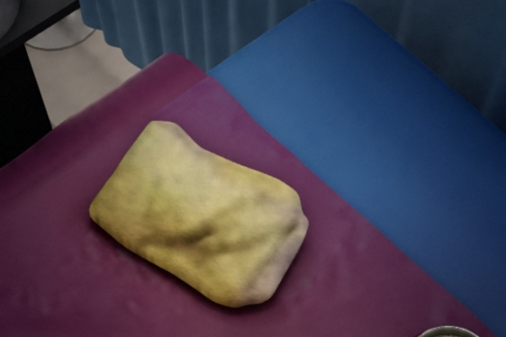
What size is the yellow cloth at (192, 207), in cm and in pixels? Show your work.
Real span ≈ 15.7 cm
Edge pixels: (120, 163), (288, 266)
Span in pixels = √((288 − 120)² + (266 − 163)²) = 197 px
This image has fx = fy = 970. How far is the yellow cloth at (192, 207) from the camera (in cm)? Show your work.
Distance = focal length × real span ÷ span in pixels = 970 × 15.7 ÷ 197 = 77.3 cm
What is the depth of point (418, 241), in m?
0.768
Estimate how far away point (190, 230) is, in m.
0.740
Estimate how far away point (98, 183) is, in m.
0.799
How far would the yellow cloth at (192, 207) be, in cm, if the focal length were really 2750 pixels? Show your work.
Distance = focal length × real span ÷ span in pixels = 2750 × 15.7 ÷ 197 = 219.2 cm
